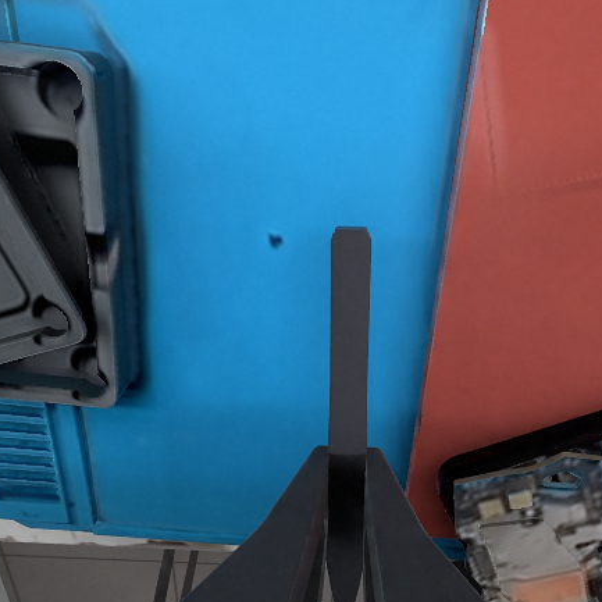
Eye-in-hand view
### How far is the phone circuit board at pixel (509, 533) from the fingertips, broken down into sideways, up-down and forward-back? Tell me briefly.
It needs 4.6 cm to the right, 4.1 cm down and 1.6 cm forward.

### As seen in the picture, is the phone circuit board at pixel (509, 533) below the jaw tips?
Yes.

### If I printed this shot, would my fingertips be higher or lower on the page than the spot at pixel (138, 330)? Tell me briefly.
The fingertips are lower in the shot.

